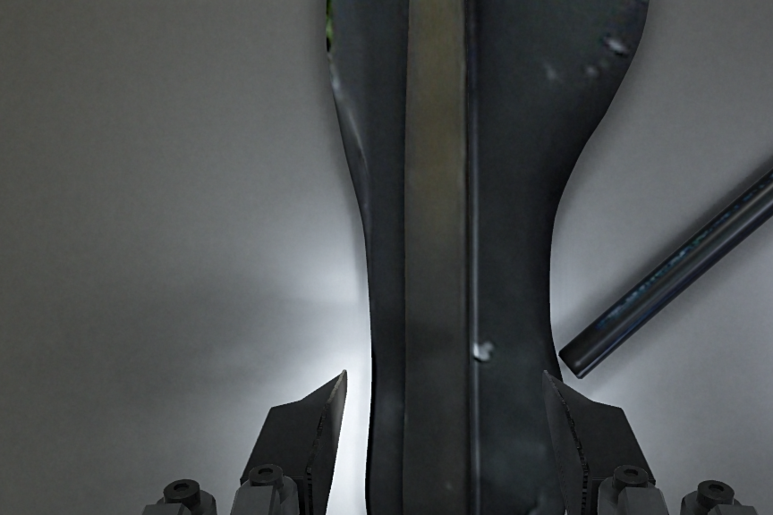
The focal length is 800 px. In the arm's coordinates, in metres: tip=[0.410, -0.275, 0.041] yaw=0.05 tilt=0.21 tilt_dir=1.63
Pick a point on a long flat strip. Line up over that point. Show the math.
Long flat strip: pixel (430, 76)
Where the gripper would land: (444, 355)
Error right in the image ~ -0.004 m
Error up in the image ~ 0.077 m
Image right, in the arm's axes = (cos(yaw), sin(yaw)) = (cos(0.05), sin(0.05)) = (0.999, 0.050)
Image up, in the arm's axes = (-sin(yaw), cos(yaw)) = (-0.050, 0.999)
Move = error right * image right + error up * image up = -0.004 * (0.999, 0.050) + 0.077 * (-0.050, 0.999) = (-0.008, 0.077) m
Goal = tip + move = (0.410, -0.275) + (-0.008, 0.077) = (0.402, -0.198) m
Length of the move = sqrt((-0.008)**2 + 0.077**2) = 0.077 m
Lined up before the move (within 0.02 m)? 0.077 >= 0.02, so no
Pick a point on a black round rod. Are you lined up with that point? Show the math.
Black round rod: pixel (758, 210)
Where the gripper would land: (444, 355)
Error right in the image ~ 0.085 m
Error up in the image ~ 0.041 m
Image right, in the arm's axes = (cos(yaw), sin(yaw)) = (cos(0.05), sin(0.05)) = (0.999, 0.050)
Image up, in the arm's axes = (-sin(yaw), cos(yaw)) = (-0.050, 0.999)
Move = error right * image right + error up * image up = 0.085 * (0.999, 0.050) + 0.041 * (-0.050, 0.999) = (0.083, 0.045) m
Goal = tip + move = (0.410, -0.275) + (0.083, 0.045) = (0.493, -0.230) m
Length of the move = sqrt(0.083**2 + 0.045**2) = 0.094 m
Lined up (within 0.02 m)? 0.094 >= 0.02, so no
